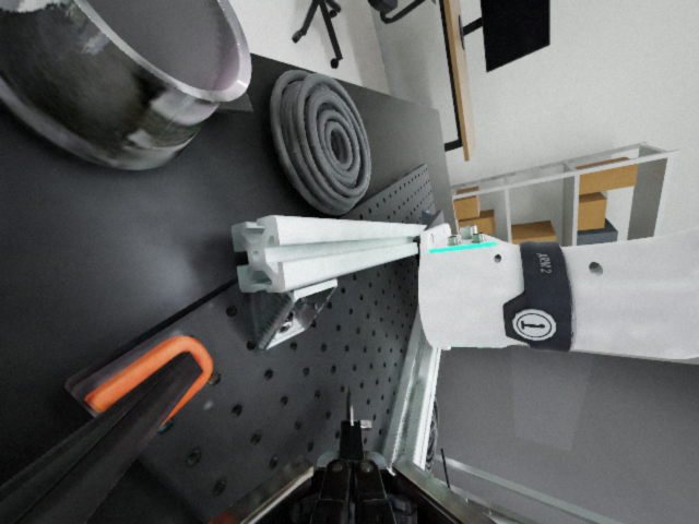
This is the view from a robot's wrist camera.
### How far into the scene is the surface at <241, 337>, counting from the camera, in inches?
I'd estimate 5.6 in.

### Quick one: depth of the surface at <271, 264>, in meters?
Approximately 0.127 m.

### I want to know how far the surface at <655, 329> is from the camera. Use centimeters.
Around 19.3 cm.

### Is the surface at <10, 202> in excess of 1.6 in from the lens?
yep

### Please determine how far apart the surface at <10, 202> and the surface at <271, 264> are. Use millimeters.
It's about 93 mm.

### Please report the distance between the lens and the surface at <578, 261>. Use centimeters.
I'd say 22.8 cm.

